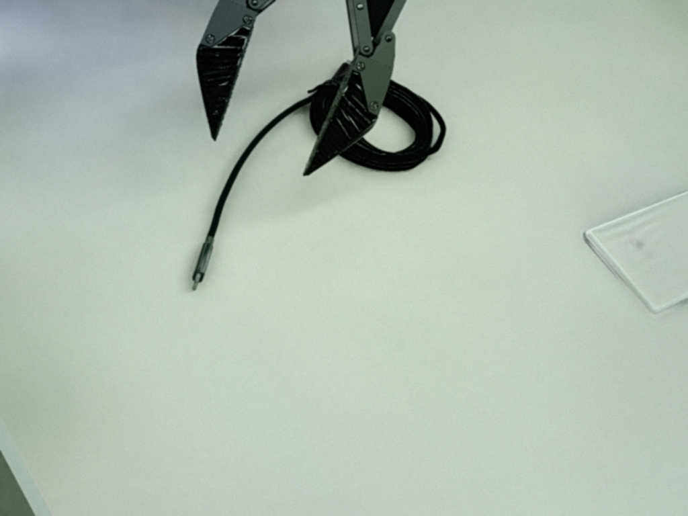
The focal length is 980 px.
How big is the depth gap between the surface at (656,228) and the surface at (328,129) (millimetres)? 202
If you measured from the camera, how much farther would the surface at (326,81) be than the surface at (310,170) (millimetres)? 155
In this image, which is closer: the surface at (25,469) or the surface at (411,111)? surface at (25,469)
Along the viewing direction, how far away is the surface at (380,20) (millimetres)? 594
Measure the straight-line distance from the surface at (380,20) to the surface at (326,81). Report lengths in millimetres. 158
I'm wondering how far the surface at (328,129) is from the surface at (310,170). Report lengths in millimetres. 27
